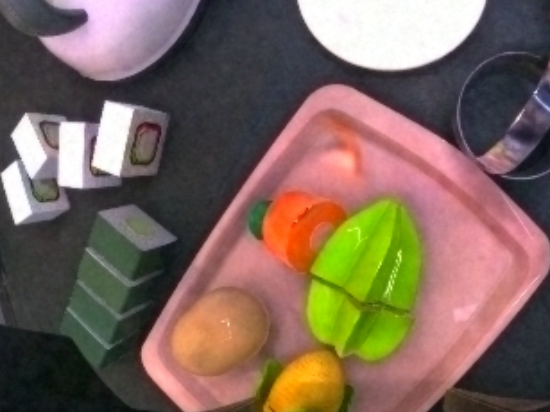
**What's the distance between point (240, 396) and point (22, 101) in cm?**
approx. 26.1 centimetres

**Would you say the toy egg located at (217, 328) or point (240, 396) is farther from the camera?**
point (240, 396)

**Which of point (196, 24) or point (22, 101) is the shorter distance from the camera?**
point (196, 24)

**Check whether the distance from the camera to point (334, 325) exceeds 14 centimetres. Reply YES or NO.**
YES

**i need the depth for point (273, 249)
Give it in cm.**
approx. 20.7 centimetres

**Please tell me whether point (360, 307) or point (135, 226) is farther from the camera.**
point (135, 226)

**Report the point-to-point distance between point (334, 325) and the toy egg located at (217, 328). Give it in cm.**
approx. 5.6 centimetres

